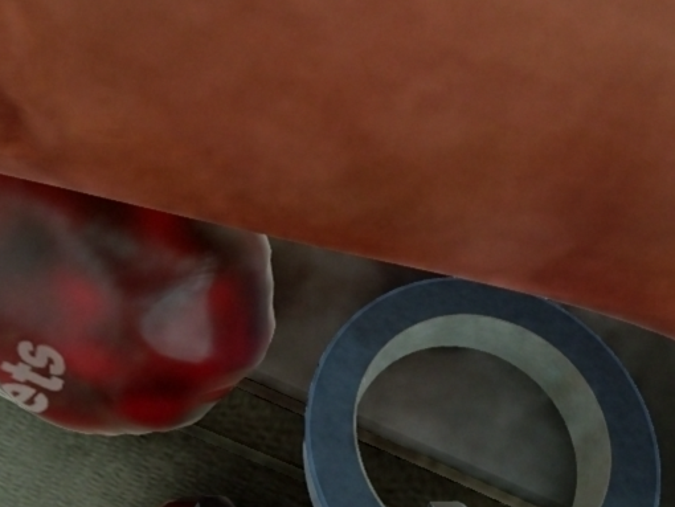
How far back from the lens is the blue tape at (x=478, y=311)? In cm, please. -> ~21.5 cm.
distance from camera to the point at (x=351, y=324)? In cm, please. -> ~20.9 cm.
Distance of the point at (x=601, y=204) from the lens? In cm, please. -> ~10.2 cm.
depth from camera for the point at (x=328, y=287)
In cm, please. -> ~24.6 cm.
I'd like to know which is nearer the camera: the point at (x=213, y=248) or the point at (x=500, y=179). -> The point at (x=500, y=179).
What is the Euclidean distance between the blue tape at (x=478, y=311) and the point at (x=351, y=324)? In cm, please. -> ~4.3 cm.
